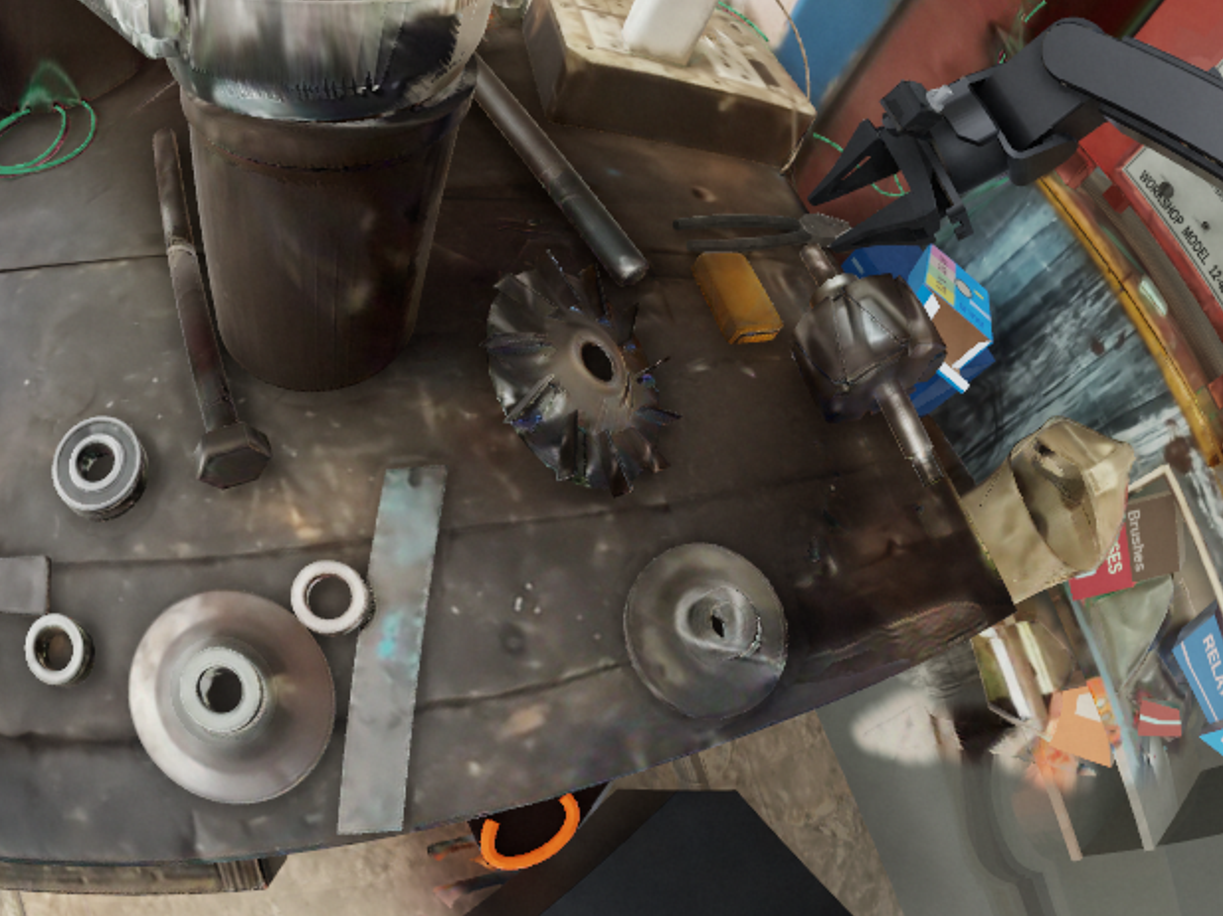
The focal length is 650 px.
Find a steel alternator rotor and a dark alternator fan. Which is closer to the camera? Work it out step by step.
Steel alternator rotor: at (851, 331), depth ~ 29.9 cm
Dark alternator fan: at (580, 438), depth ~ 26.3 cm
Comparison: 26.3 < 29.9
Answer: dark alternator fan
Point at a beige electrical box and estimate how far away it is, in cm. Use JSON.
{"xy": [695, 109], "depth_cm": 42.8}
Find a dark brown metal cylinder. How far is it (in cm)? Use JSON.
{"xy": [343, 297], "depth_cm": 21.8}
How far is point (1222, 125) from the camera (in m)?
0.21
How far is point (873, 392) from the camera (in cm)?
32.3
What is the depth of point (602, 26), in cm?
40.7
